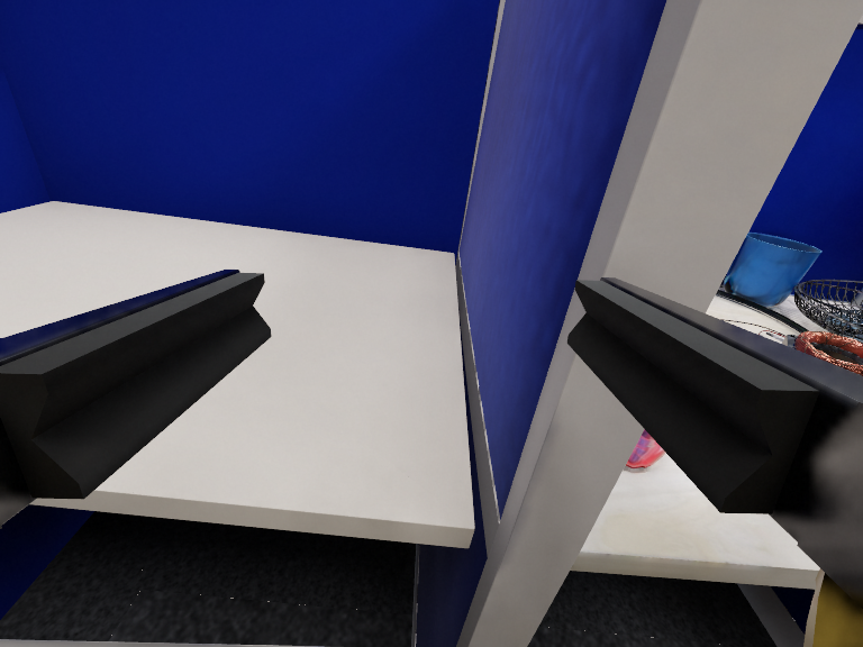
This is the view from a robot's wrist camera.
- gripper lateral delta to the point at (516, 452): Right by 59 millimetres
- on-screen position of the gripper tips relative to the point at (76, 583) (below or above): Above
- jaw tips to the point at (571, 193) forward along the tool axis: 84 millimetres
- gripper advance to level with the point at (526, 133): 226 millimetres
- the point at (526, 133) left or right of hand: Right
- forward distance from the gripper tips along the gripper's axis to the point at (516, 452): 83 millimetres
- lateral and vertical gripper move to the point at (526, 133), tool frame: Right by 82 millimetres, up by 83 millimetres
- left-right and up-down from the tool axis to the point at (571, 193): Right by 77 millimetres, up by 34 millimetres
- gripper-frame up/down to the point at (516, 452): Down by 129 millimetres
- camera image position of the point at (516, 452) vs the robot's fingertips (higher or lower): Lower
